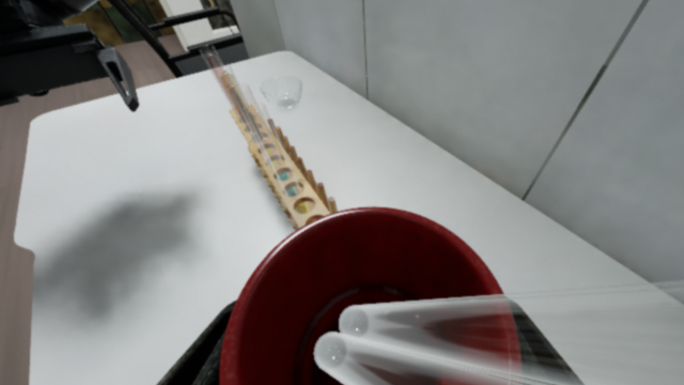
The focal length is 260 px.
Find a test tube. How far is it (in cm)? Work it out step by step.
Position in the image: (273, 141)
Endpoints: (252, 103), (298, 195)
Size in pixels = sqrt((298 - 252)^2 + (195 - 103)^2) = 103 px
Real size ≈ 10.4 cm
Depth = focal length * real size / size in pixels = 260 * 10.4 / 103 = 26.3 cm
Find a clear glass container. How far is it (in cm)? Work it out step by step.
Position in the image: (284, 86)
Endpoints: (262, 92), (301, 92)
Size in pixels = 301 - 262 = 39 px
Real size ≈ 8.7 cm
Depth = focal length * real size / size in pixels = 260 * 8.7 / 39 = 58.0 cm
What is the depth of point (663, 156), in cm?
25.5
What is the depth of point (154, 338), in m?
0.27
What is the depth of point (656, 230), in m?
0.29
